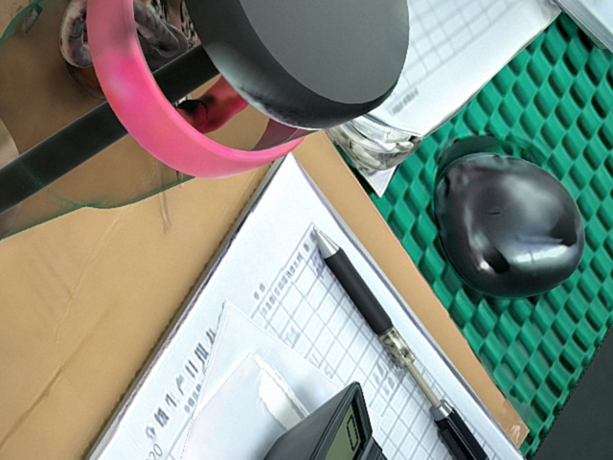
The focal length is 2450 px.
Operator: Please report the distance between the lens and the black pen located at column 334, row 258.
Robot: roughly 105.0 centimetres
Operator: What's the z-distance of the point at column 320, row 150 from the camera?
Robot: roughly 108.8 centimetres
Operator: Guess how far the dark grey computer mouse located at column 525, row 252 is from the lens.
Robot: roughly 114.5 centimetres
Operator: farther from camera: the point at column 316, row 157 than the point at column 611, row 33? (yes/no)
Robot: no
